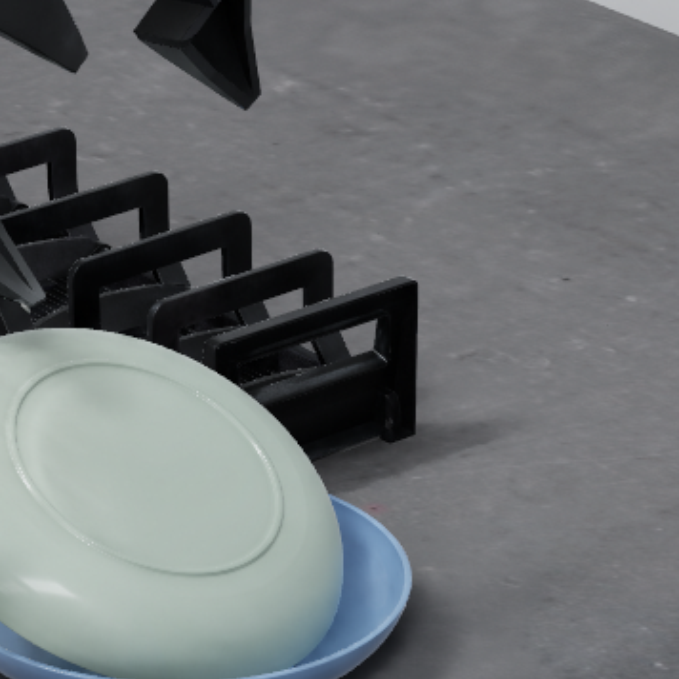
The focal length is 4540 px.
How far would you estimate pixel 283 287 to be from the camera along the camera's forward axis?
204.8cm

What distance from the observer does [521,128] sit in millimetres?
2407

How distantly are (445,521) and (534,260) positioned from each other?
0.964ft

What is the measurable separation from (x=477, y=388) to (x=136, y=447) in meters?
0.29

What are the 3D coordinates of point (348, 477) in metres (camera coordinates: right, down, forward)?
(0.004, 0.062, 2.022)

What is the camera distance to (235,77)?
171.3 centimetres

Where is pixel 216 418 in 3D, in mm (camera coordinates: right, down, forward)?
(-52, 33, 1901)

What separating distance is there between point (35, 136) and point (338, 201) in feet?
0.66

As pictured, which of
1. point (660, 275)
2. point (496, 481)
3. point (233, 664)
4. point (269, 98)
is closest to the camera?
point (233, 664)

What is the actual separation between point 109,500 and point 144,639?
0.07 metres

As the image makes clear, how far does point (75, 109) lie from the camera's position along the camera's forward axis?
7.937 feet

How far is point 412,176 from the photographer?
7.691 ft

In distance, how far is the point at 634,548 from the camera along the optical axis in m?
1.97

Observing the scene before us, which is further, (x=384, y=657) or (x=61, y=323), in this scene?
(x=61, y=323)

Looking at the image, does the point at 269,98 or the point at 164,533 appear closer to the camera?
the point at 164,533

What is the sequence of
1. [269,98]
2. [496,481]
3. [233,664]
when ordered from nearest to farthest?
[233,664], [496,481], [269,98]

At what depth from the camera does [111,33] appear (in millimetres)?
2525

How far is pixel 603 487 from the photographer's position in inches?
79.49

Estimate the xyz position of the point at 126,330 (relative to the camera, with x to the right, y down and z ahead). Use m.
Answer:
(-0.100, -0.004, 2.126)

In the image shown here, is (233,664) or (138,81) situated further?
(138,81)

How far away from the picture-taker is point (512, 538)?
1.97 m

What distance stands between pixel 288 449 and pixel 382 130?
0.52 metres

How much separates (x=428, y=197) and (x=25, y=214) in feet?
0.97
